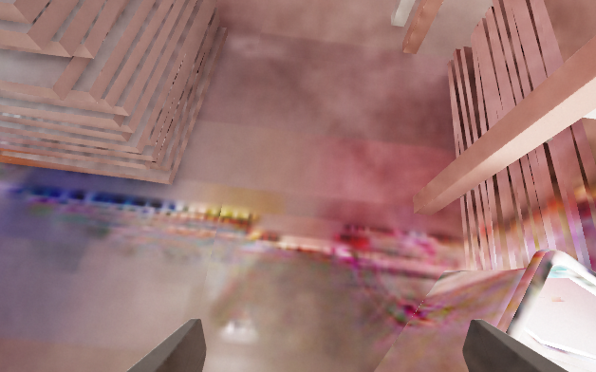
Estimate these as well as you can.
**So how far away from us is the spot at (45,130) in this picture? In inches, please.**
18.1 inches

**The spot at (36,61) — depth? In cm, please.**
33.6 centimetres

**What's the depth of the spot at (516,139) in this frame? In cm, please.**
33.7 centimetres

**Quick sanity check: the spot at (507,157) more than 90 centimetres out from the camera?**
No

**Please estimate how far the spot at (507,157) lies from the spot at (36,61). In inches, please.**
23.5 inches

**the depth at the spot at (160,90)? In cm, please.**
50.4 centimetres

